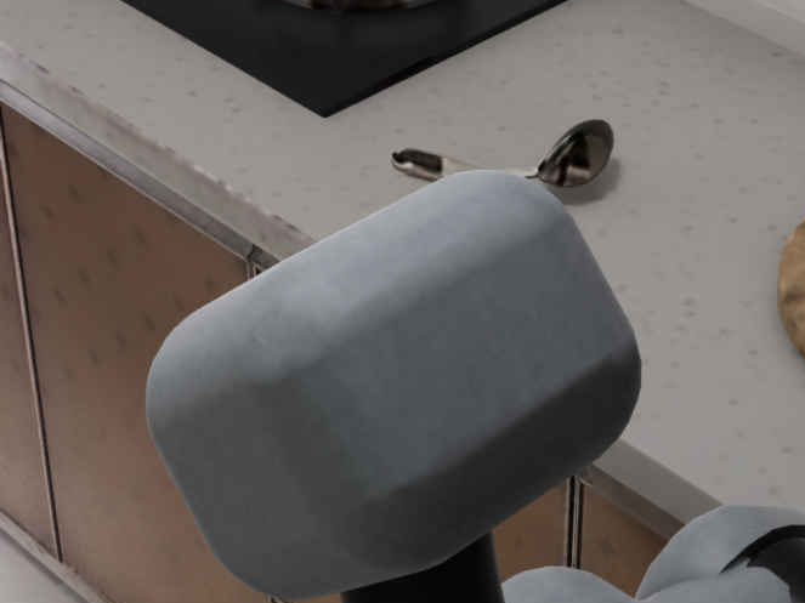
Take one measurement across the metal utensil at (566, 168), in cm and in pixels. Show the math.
Real size ≈ 4.4 cm
Endpoints: (552, 145), (576, 186)
Apparent size = √((576 − 552)² + (186 − 145)²) = 48 px
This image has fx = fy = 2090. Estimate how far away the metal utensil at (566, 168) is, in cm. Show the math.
Depth = focal length × real size / apparent size = 2090 × 4.4 / 48 = 191.6 cm
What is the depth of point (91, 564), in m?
2.450
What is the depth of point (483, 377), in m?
0.720
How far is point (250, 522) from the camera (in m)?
0.742
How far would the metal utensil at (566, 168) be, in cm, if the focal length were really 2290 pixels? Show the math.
Depth = focal length × real size / apparent size = 2290 × 4.4 / 48 = 209.9 cm
